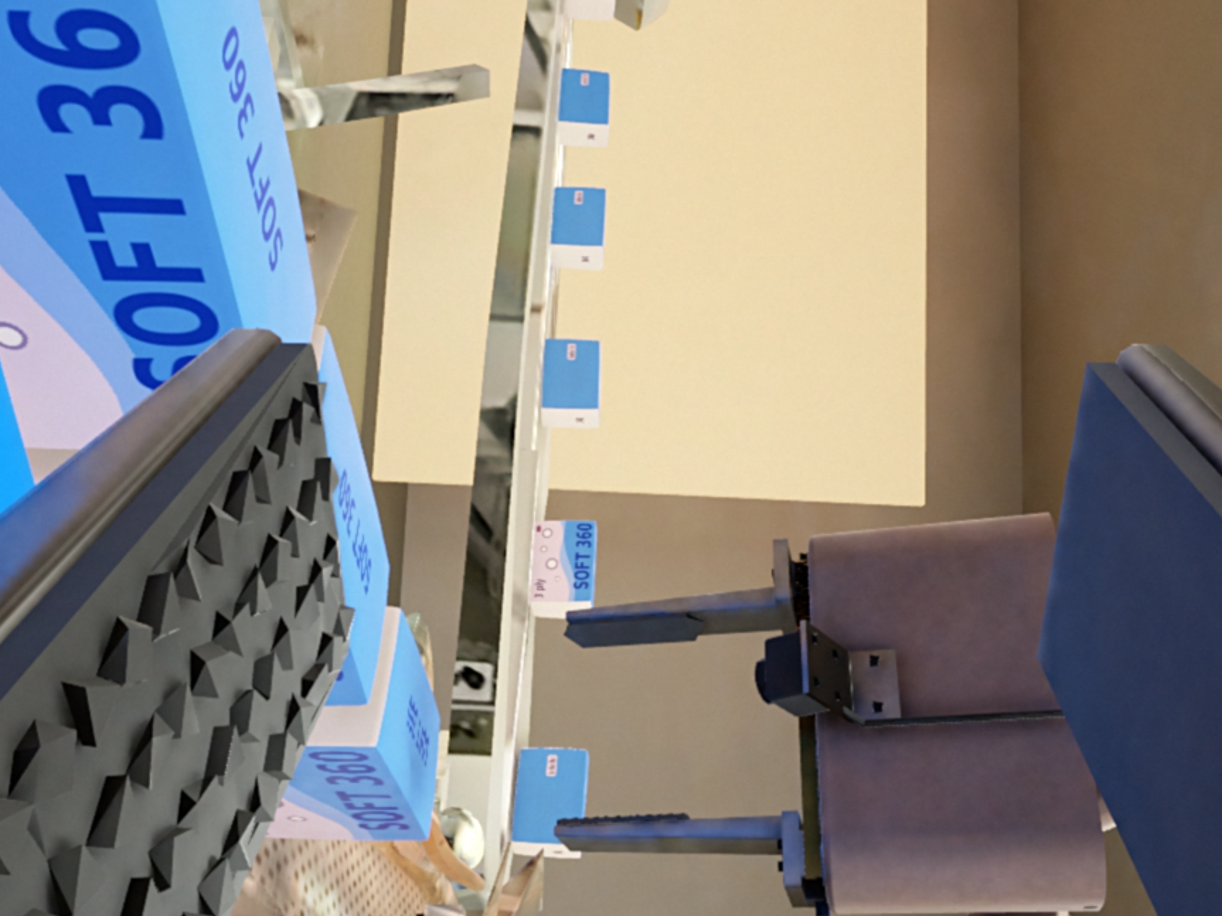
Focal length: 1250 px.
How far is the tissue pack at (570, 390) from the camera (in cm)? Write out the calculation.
Actual size ≈ 14.3 cm
Endpoints: (570, 338), (570, 427)
Size in pixels = 427 - 338 = 89 px
Distance = focal length × actual size / size in pixels = 1250 × 14.3 / 89 = 200.8 cm
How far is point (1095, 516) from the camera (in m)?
0.08
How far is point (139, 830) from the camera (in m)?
0.06
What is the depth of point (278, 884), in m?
0.62
